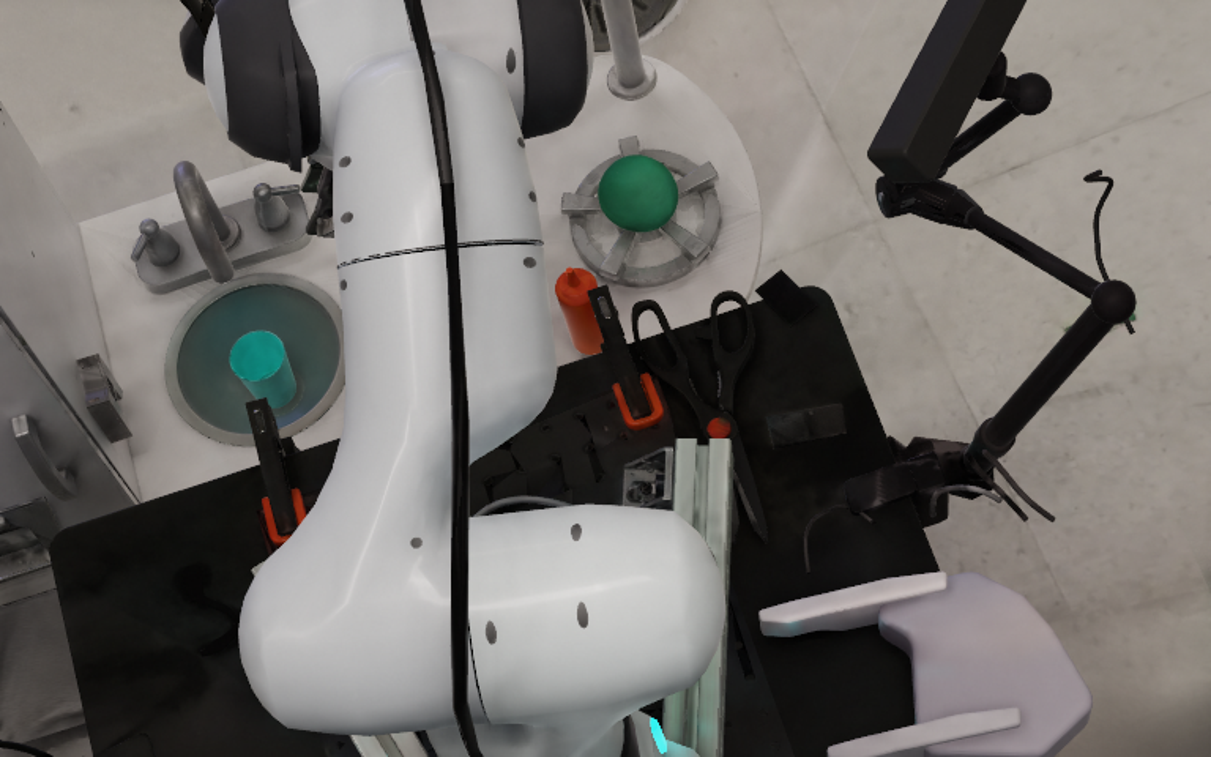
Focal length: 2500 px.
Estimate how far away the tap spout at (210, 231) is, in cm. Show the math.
Physical span ≈ 10.5 cm
Edges: (179, 162), (231, 278)
Apparent span = √((231 − 179)² + (278 − 162)²) = 127 px
Depth = focal length × physical span ÷ apparent span = 2500 × 10.5 ÷ 127 = 206.7 cm
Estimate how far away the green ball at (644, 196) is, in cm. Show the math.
Physical span ≈ 6.8 cm
Edges: (602, 175), (674, 211)
Apparent span = √((674 − 602)² + (211 − 175)²) = 80 px
Depth = focal length × physical span ÷ apparent span = 2500 × 6.8 ÷ 80 = 212.5 cm
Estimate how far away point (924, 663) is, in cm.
166.1
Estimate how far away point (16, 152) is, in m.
2.052
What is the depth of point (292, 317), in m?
2.208
